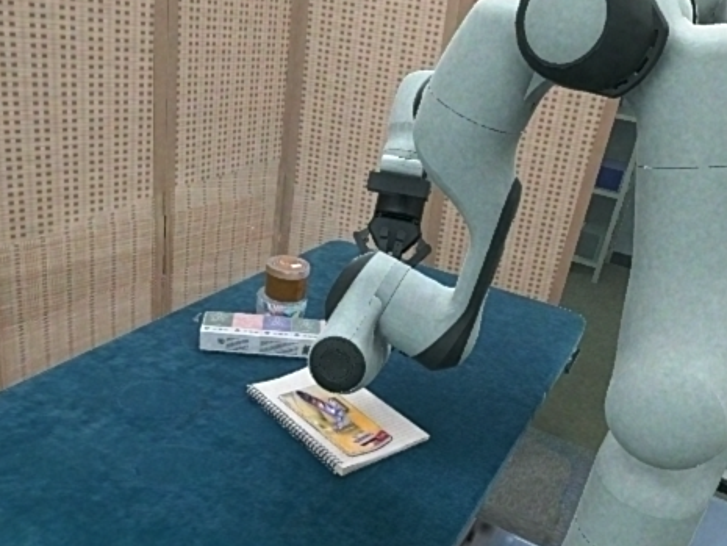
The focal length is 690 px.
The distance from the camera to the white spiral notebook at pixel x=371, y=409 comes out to 112 centimetres.
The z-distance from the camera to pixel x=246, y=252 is 215 centimetres.
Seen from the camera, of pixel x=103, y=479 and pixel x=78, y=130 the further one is pixel x=78, y=130.
